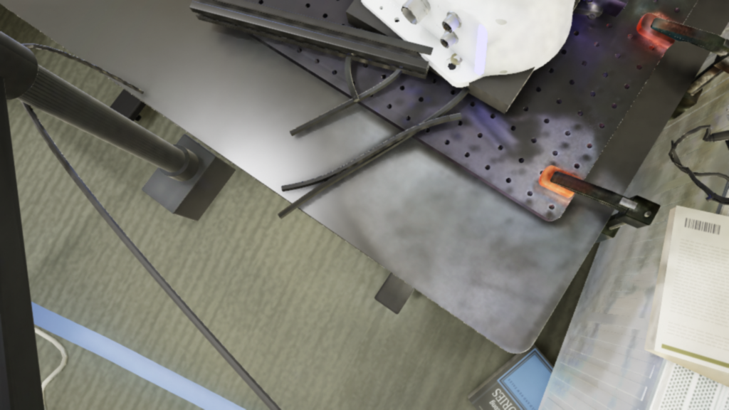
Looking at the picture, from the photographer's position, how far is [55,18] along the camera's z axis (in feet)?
1.933

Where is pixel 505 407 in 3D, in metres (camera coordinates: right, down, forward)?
(0.336, 0.481, 1.114)

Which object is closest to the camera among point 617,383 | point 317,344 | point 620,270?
point 617,383

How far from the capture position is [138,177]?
1351 mm

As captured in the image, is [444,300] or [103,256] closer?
[444,300]

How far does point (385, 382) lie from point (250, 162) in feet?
2.763

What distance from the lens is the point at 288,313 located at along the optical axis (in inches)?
48.82

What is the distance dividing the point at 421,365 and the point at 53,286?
1043mm

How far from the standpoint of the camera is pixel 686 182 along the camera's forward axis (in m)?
0.805

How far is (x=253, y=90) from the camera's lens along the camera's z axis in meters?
0.546

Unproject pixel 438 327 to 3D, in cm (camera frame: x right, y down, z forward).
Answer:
(19.0, 31.4, 119.7)

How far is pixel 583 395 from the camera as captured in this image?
2.783ft

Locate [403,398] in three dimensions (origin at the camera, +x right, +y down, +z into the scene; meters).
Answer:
(0.097, 0.486, 1.175)

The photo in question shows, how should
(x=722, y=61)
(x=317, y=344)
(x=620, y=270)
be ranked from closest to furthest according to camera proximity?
(x=722, y=61) < (x=620, y=270) < (x=317, y=344)

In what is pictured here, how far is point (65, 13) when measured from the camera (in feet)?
1.933

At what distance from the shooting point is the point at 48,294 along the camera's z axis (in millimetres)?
1314

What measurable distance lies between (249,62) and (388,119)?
18.2 centimetres

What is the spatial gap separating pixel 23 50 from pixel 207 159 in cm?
24.1

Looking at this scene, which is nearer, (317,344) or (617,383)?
(617,383)

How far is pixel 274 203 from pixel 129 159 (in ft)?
1.498

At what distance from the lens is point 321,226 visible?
1273mm

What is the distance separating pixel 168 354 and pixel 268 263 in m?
0.357

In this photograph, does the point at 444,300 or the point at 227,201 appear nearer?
the point at 444,300
